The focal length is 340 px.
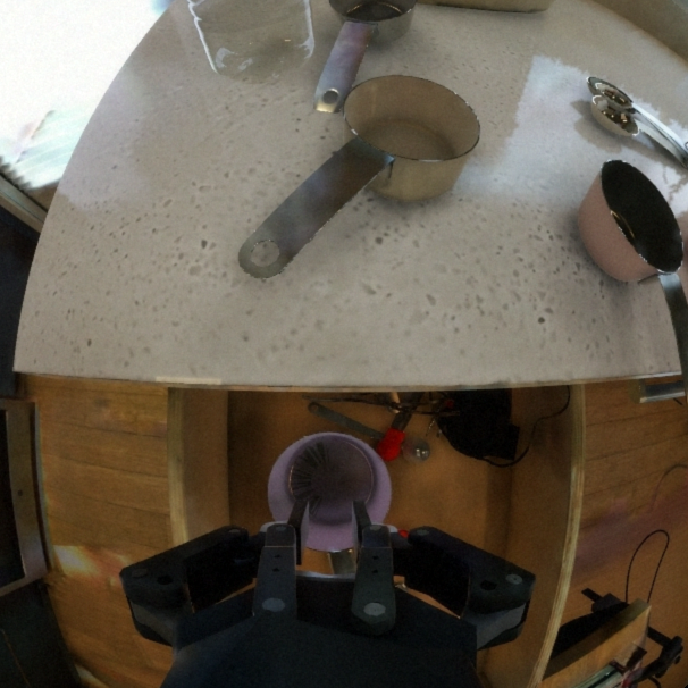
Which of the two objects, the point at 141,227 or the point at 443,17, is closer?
the point at 141,227

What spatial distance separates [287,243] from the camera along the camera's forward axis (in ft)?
0.318

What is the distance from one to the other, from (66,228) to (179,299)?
9.2 cm

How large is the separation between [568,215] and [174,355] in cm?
19.2

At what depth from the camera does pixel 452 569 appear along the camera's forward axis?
98mm

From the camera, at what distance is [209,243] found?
128 millimetres

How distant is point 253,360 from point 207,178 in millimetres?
88

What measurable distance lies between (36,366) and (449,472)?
0.290 meters

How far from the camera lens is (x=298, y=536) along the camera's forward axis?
0.430 ft

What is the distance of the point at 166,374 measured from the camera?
0.385ft

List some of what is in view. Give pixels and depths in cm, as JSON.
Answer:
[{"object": "medium measuring cup", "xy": [624, 200], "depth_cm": 12.7}, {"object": "beige measuring cup", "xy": [385, 115], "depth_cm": 13.6}, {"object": "silver measuring spoons", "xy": [614, 115], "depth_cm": 15.4}, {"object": "small red measuring spoon", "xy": [393, 441], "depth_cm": 25.3}]

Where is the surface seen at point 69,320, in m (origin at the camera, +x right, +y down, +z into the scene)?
(-0.126, -0.010, 0.120)

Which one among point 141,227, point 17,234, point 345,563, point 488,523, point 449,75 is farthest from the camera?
point 17,234

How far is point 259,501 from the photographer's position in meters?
0.249

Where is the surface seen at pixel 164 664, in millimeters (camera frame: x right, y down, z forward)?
(-721, 1313, 788)

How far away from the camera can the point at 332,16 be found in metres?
0.166

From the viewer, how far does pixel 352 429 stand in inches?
10.22

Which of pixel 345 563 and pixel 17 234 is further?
pixel 17 234
